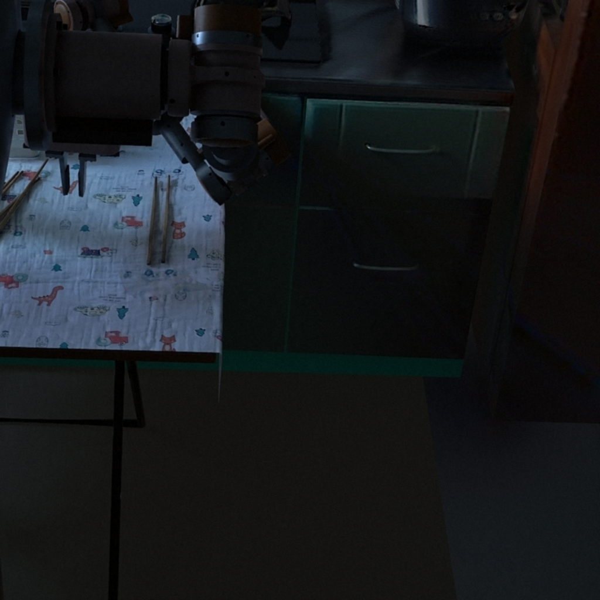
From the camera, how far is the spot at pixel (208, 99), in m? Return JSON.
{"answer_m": 1.51}
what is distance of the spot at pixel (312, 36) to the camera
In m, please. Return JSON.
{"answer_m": 2.80}
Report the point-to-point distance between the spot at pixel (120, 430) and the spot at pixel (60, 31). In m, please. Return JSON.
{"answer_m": 1.18}
